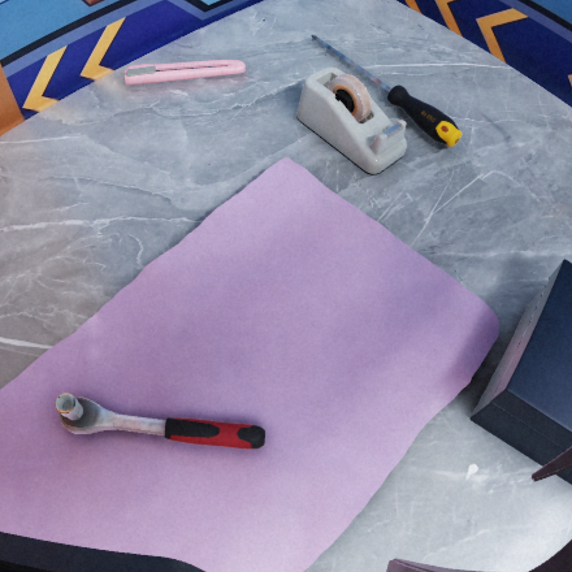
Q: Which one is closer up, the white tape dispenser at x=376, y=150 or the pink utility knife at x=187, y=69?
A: white tape dispenser
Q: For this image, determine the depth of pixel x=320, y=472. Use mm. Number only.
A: 357
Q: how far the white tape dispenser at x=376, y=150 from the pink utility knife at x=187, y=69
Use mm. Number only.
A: 247
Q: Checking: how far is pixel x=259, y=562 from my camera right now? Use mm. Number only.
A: 324
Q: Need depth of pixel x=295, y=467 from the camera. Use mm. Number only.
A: 359
